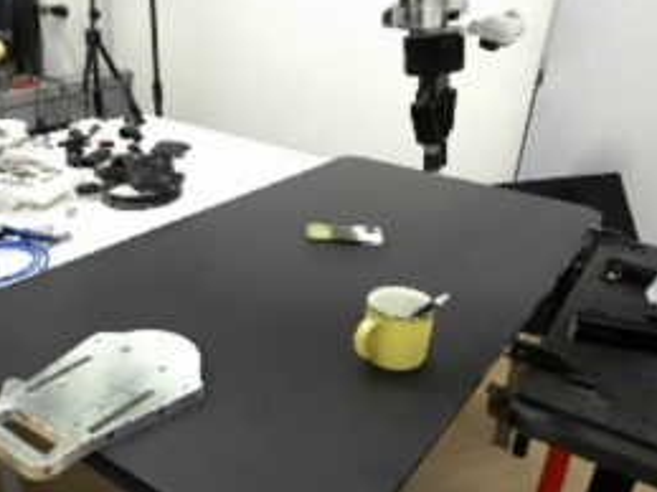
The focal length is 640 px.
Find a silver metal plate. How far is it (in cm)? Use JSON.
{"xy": [90, 412], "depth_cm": 73.2}
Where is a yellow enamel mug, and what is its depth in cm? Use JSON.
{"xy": [402, 353], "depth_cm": 84.9}
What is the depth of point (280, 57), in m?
2.52
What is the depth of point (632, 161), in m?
2.10
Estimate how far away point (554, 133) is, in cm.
217.8
